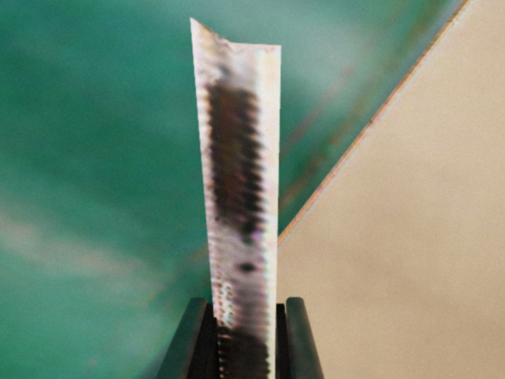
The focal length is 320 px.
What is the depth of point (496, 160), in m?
0.12
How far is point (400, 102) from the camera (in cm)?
11.0
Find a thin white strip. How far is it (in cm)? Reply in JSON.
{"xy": [254, 76], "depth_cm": 5.4}
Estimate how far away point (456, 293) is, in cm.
13.5
